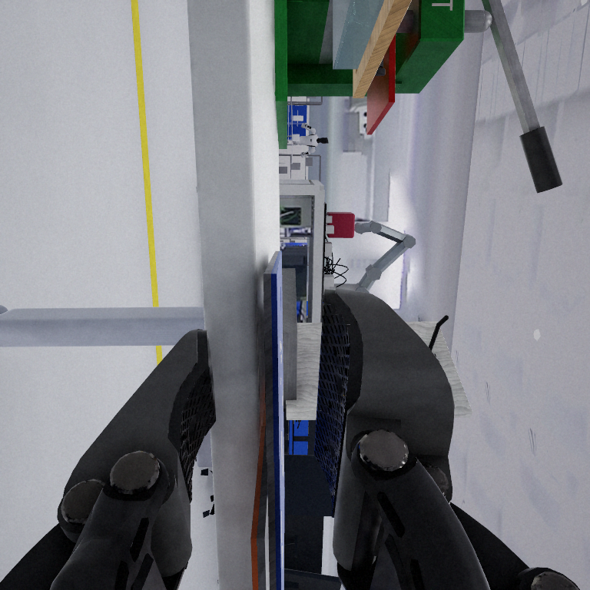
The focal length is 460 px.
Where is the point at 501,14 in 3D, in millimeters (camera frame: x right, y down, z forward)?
(210, -286, 470)

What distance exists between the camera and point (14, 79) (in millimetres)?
1154

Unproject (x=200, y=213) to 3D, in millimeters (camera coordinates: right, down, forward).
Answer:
(-30, -26, 146)

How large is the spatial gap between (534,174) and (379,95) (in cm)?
18.6

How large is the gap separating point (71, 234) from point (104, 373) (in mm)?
559

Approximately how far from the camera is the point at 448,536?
0.063m

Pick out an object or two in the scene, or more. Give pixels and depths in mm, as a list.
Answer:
- green press (303,41): 491 mm
- flat rectangular panel (273,463): 130 mm

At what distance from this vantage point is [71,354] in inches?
57.77

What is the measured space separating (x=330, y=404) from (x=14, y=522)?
4.558 feet

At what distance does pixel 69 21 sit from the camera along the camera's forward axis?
4.708 ft

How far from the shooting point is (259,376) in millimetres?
163

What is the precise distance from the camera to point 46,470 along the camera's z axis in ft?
4.327

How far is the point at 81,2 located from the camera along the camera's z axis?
151.2 centimetres

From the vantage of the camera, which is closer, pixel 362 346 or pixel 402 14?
pixel 362 346

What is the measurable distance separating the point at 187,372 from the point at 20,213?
1293mm

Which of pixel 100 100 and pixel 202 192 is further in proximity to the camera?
pixel 100 100

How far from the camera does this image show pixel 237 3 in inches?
5.19

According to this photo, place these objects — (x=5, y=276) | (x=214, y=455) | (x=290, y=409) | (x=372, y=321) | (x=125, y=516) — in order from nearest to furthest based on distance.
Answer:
(x=125, y=516)
(x=372, y=321)
(x=214, y=455)
(x=290, y=409)
(x=5, y=276)
